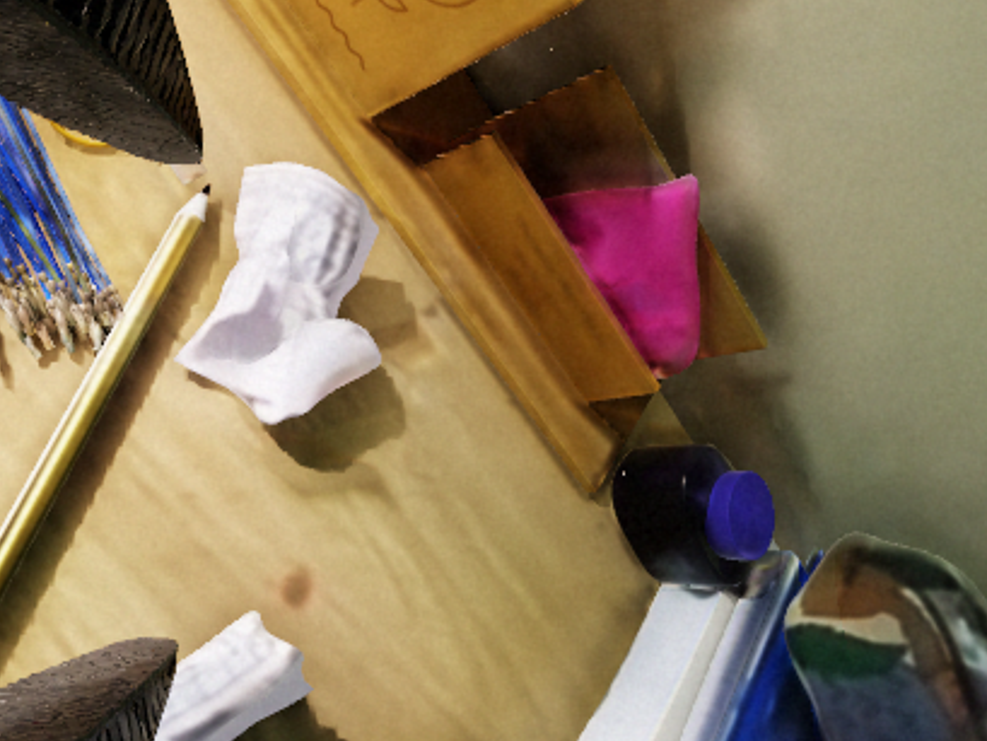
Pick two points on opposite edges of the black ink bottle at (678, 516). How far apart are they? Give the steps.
Actual size ~ 6.7 cm
Edges: (662, 444), (695, 586)
Size in the image = sqrt((695 - 662)**2 + (586 - 444)**2) = 146 px
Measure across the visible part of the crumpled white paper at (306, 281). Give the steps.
Actual size ~ 8.1 cm
Edges: (256, 417), (342, 185)
Size in the image = sqrt((342 - 256)**2 + (417 - 185)**2) = 247 px
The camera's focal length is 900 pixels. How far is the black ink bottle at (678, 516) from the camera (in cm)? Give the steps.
Depth = focal length * actual size / size in the image = 900 * 6.7 / 146 = 41.3 cm
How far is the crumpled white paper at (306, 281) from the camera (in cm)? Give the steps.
Depth = focal length * actual size / size in the image = 900 * 8.1 / 247 = 29.5 cm
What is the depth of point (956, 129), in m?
0.30
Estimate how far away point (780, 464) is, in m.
0.45
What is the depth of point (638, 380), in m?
0.38
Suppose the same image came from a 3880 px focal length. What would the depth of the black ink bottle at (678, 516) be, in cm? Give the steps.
Depth = focal length * actual size / size in the image = 3880 * 6.7 / 146 = 178.1 cm
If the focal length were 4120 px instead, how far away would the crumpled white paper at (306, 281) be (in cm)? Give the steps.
Depth = focal length * actual size / size in the image = 4120 * 8.1 / 247 = 135.1 cm
